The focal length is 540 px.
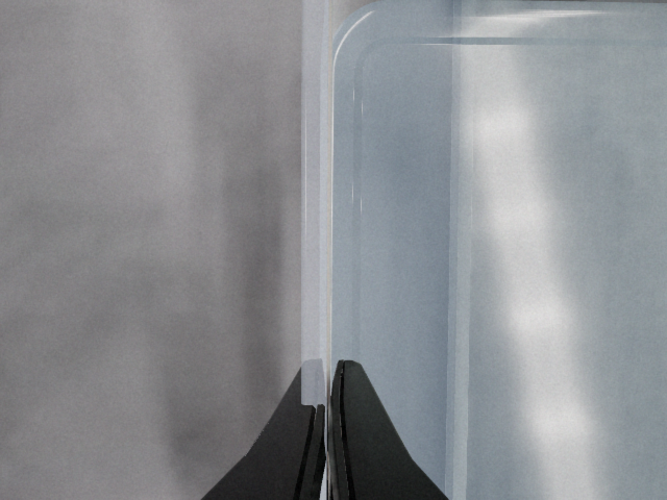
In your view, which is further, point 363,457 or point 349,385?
point 349,385

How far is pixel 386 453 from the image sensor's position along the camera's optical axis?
0.067 m

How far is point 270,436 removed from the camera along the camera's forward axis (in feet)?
0.232

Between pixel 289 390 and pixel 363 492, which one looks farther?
pixel 289 390

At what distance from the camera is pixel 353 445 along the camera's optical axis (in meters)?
0.070

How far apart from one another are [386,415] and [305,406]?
0.012 m

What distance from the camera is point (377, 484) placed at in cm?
6.1

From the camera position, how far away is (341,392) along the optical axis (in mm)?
87

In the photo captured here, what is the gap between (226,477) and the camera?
61 millimetres

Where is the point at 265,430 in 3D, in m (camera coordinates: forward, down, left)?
(0.072, 0.024, 0.009)

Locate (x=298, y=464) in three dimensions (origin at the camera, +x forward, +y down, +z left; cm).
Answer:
(6.4, 2.6, 0.4)

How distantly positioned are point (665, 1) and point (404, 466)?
0.430 feet

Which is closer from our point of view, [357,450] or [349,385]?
[357,450]

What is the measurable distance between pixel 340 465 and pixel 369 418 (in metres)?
0.013

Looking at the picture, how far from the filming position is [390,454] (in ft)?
0.220

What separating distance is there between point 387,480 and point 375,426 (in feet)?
0.044

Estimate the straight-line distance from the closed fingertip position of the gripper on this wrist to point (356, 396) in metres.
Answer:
0.018

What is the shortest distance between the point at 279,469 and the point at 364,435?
1.4 centimetres

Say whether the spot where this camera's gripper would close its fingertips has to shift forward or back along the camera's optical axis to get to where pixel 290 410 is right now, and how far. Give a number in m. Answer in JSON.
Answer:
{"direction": "back", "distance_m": 0.023}

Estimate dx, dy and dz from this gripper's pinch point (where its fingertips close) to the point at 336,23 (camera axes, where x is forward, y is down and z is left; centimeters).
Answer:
(2.3, -7.9, -0.2)

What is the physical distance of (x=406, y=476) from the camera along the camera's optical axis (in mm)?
62

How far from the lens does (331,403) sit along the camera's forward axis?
0.269ft

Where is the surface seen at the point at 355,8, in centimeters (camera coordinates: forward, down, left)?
(12.8, -5.8, -0.5)
